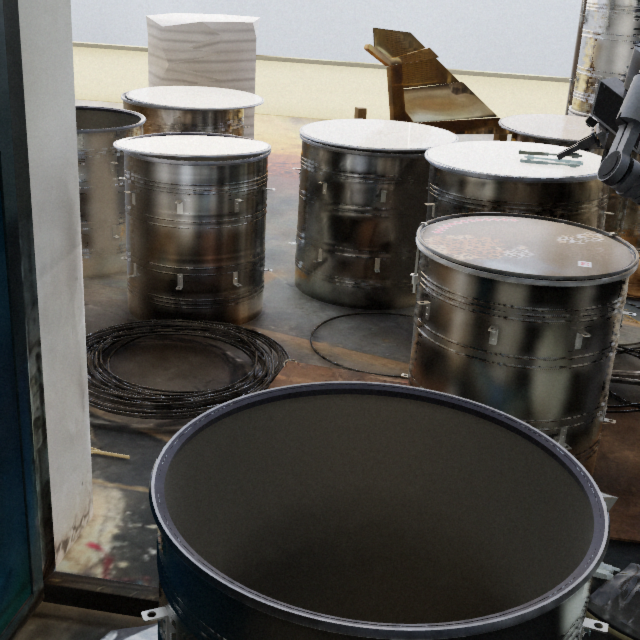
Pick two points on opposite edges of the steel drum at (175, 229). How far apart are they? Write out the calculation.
Actual span ≈ 37.2 cm
Endpoints: (126, 229), (265, 229)
Apparent span = 265 - 126 = 139 px
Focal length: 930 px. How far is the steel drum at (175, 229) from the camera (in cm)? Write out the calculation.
Distance from the camera = focal length · actual span / apparent span = 930 · 37.2 / 139 = 248.9 cm
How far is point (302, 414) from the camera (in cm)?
114.9
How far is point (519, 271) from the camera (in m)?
1.620
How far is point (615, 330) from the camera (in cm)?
172.5
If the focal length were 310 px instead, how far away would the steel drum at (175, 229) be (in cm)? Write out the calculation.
Distance from the camera = focal length · actual span / apparent span = 310 · 37.2 / 139 = 83.0 cm
